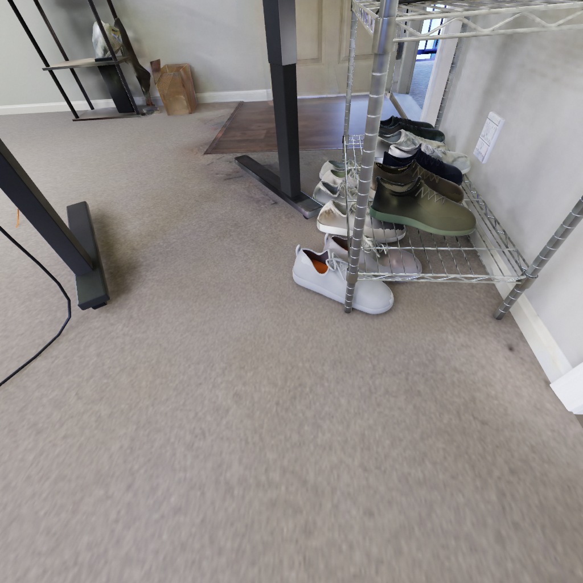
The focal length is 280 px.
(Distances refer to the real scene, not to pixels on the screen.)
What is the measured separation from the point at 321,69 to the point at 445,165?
5.625 feet

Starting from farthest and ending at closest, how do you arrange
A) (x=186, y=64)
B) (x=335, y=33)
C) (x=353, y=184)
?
(x=186, y=64) > (x=335, y=33) > (x=353, y=184)

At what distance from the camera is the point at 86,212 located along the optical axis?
112.6cm

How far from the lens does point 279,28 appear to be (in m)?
0.745

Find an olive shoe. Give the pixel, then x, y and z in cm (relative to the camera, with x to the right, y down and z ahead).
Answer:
[389,202], at (26.6, -23.9, 74.4)

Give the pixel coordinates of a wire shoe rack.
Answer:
(381, 38)

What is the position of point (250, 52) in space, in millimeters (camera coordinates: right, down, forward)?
(-318, -1869, 2148)

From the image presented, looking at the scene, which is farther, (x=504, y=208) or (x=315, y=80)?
(x=315, y=80)

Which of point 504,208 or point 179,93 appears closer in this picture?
point 504,208

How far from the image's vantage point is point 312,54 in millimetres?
1952

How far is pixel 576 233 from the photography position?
559 mm

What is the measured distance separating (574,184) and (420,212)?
28.9 centimetres

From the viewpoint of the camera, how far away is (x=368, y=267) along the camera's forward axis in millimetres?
830

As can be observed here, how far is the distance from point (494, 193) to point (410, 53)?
1798mm

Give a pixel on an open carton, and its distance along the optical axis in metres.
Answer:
[175,103], 2.169 metres

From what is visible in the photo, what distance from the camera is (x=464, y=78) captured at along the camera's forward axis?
3.324 feet

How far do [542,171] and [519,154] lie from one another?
110 mm

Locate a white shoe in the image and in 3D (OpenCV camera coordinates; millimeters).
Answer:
[314, 265], at (71, -82, 853)

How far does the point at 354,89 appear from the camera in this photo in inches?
82.09

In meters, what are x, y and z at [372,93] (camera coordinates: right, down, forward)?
(0.116, -0.284, 0.394)

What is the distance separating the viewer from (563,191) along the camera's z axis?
0.592 metres
